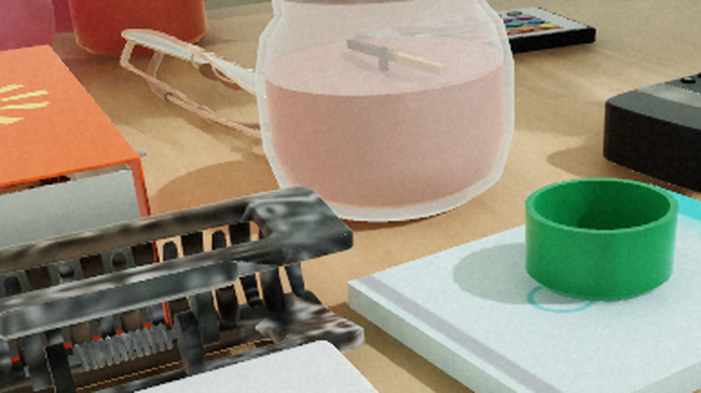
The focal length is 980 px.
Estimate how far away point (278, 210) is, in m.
0.184
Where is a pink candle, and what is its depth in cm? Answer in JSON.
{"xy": [372, 136], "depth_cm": 23.1}
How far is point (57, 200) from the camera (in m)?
0.186
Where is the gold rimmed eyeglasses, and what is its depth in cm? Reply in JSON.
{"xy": [218, 66], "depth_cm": 31.7}
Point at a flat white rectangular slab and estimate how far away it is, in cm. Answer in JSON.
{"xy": [455, 306], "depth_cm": 19.4}
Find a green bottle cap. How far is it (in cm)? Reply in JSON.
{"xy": [609, 232], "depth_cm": 18.4}
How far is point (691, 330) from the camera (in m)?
0.180
